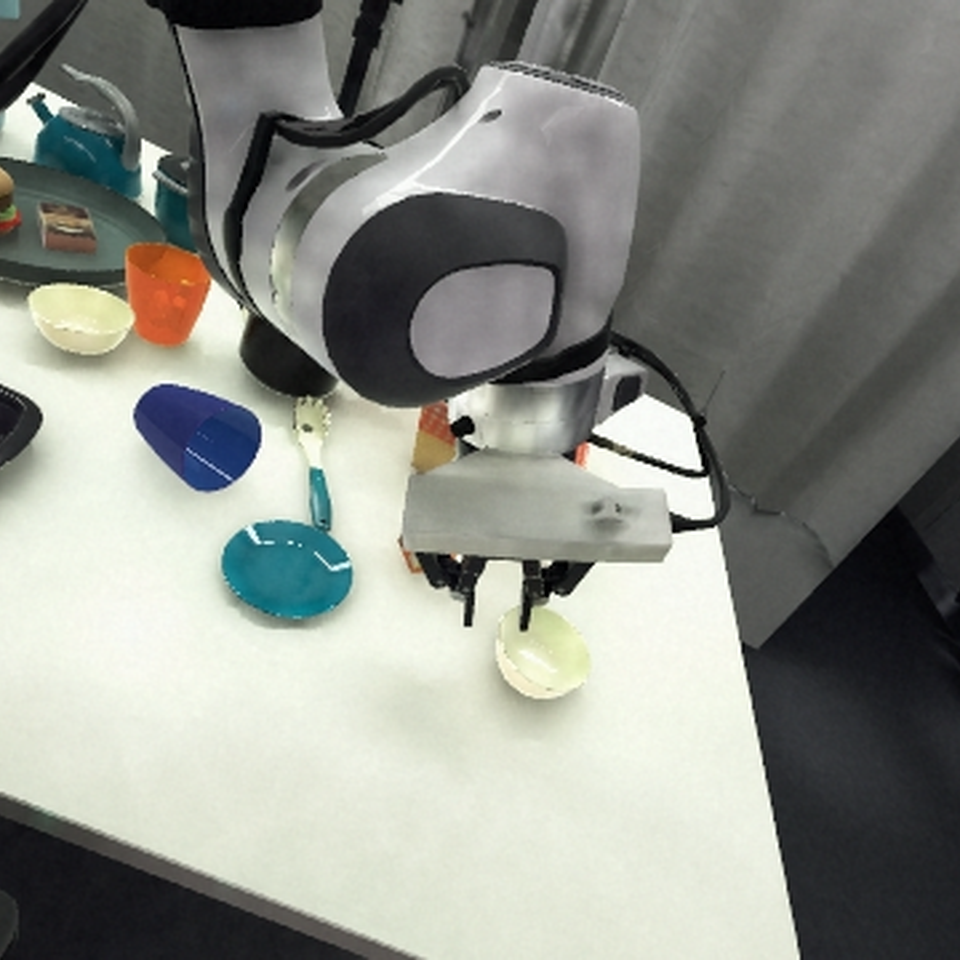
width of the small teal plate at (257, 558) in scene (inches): 3.9
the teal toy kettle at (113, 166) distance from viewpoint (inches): 31.9
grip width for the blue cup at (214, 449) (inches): 2.7
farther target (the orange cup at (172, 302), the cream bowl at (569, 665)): orange cup
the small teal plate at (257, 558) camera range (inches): 19.8
